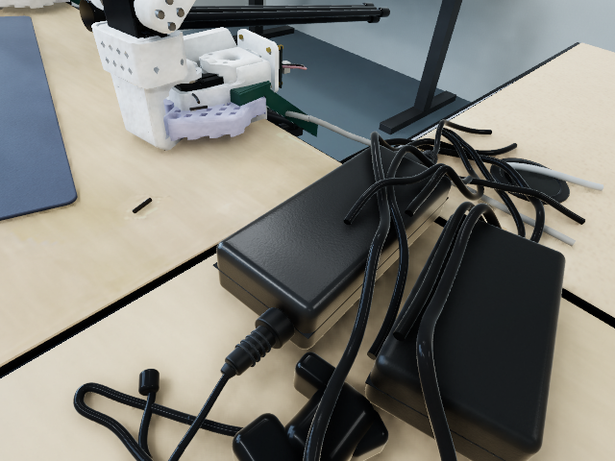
The distance from the camera to the folded stand near [258, 15] comes out to 562 mm.
The 3D distance between the folded stand near [258, 15] and the black cable near [431, 320] comes to 536 mm.
The nearer to the camera, of the spot at [99, 216] and the black cable near [431, 320], is the black cable near [431, 320].
In the depth comparison of the spot at [405, 438] and the spot at [371, 165], the closer one is the spot at [405, 438].
From the lens, the spot at [547, 166] is about 340 mm away.
From the lens, the spot at [20, 269] is about 216 mm away.
Depth comparison of the spot at [273, 337] and the spot at [347, 100]: the farther is the spot at [347, 100].
